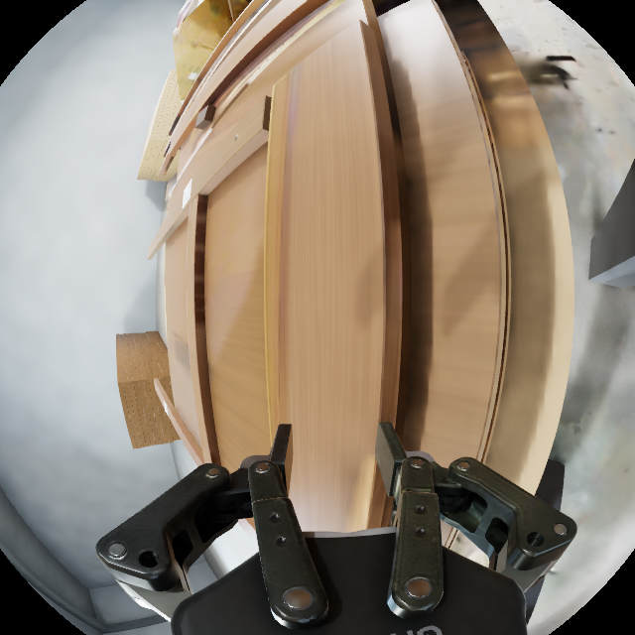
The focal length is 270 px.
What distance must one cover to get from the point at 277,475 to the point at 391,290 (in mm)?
101

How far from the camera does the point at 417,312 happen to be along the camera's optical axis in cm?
15.6

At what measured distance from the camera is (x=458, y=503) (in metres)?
0.078

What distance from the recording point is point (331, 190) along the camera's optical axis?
15.3 centimetres

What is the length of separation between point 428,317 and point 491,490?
4.12 inches

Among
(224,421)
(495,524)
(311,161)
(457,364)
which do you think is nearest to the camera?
(495,524)

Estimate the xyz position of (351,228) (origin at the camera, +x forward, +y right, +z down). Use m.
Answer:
(0.144, 0.019, -0.049)

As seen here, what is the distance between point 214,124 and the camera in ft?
1.225

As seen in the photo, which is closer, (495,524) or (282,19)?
(495,524)

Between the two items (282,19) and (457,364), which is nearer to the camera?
(457,364)

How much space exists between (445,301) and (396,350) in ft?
0.133

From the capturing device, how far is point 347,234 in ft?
0.481

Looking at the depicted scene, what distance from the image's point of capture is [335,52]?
0.136m

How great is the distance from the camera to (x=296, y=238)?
18.2cm

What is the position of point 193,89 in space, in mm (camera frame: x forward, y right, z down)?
(581, -393, -725)

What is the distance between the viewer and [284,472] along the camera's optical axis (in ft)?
0.315

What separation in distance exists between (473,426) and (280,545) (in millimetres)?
127
